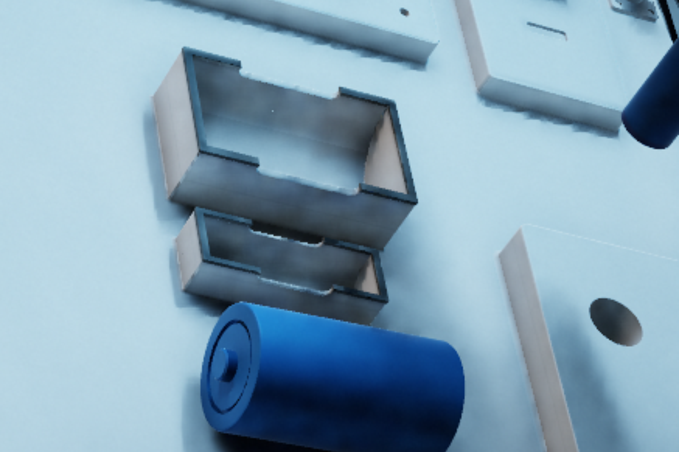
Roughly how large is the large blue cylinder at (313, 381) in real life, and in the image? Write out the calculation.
True size ≈ 6.6 cm
Edges: (203, 361), (462, 409)
Apparent size = √((462 − 203)² + (409 − 361)²) = 263 px
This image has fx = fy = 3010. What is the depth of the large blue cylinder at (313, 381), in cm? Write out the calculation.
Depth = focal length × true size ÷ apparent size = 3010 × 6.6 ÷ 263 = 75.5 cm
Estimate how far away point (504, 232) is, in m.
0.854
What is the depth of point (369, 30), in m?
0.876
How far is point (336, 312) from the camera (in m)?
0.792
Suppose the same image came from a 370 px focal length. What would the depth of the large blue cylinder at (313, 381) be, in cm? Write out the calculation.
Depth = focal length × true size ÷ apparent size = 370 × 6.6 ÷ 263 = 9.3 cm
